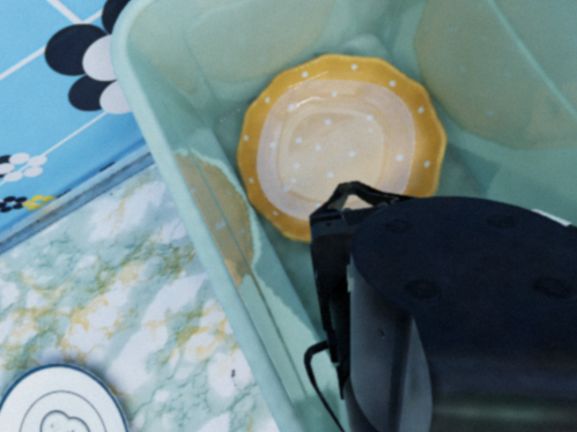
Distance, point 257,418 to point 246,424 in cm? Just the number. 1.3
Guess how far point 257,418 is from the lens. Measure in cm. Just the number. 40.2
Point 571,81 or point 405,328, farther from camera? point 571,81
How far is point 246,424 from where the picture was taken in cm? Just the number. 40.2
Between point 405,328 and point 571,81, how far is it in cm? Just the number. 24.0
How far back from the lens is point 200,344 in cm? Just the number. 41.4
